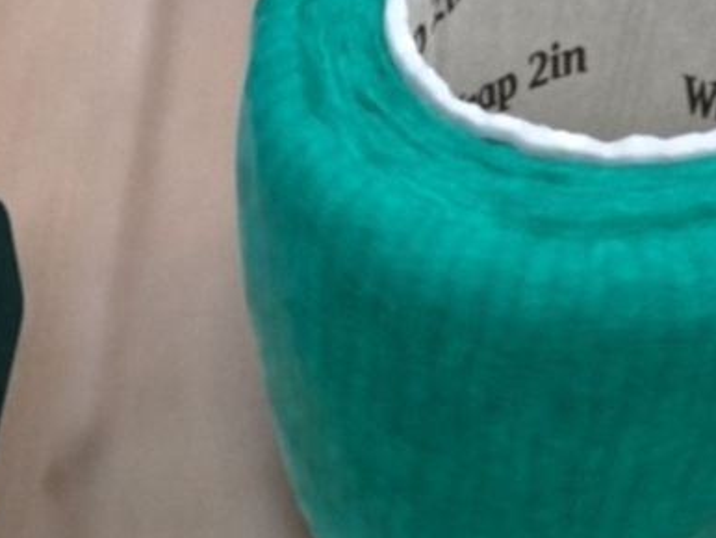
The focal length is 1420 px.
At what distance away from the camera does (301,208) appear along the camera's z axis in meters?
0.08

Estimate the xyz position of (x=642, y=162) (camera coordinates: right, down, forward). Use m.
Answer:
(0.016, -0.006, 0.081)

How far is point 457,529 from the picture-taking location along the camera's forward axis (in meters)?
0.10

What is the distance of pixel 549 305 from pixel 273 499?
5.9 cm

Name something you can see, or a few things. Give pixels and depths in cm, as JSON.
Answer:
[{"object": "green bandage roll", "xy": [533, 127], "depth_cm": 8.2}]

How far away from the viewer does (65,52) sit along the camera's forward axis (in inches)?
6.43

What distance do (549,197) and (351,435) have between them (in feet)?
0.08

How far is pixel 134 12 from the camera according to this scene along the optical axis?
0.17 metres

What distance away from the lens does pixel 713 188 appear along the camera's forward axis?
3.10 inches

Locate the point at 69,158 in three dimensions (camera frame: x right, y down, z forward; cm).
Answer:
(-3.1, -1.2, 15.4)

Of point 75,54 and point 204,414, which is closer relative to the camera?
point 204,414

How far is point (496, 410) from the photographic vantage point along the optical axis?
8.4 centimetres

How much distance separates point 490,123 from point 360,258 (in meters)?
0.01

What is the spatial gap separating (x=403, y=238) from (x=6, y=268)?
0.04m

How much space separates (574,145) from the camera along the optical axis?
0.08 meters

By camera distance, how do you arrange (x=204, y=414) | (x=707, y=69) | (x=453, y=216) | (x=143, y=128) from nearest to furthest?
(x=453, y=216), (x=707, y=69), (x=204, y=414), (x=143, y=128)

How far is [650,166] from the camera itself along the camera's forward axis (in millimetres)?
80

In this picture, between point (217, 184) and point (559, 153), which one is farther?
point (217, 184)
